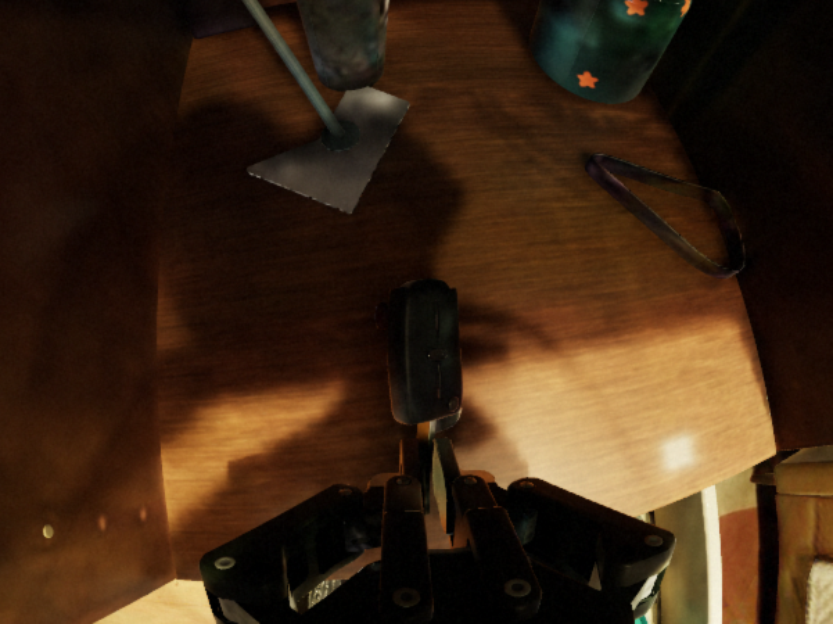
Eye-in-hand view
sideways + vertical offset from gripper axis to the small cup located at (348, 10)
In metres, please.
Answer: It's 0.035 metres left and 0.210 metres up in the gripper's frame.
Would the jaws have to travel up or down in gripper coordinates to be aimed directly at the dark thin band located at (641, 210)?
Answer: In the gripper frame, pointing straight at the dark thin band located at (641, 210) requires the gripper to move up.
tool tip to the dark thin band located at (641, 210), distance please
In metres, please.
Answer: The gap is 0.176 metres.
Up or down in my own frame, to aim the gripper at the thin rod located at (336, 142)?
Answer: In the gripper's frame, the vertical direction toward the thin rod located at (336, 142) is up.
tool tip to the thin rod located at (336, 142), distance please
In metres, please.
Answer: The gap is 0.170 metres.
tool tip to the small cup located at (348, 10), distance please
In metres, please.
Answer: The gap is 0.215 metres.
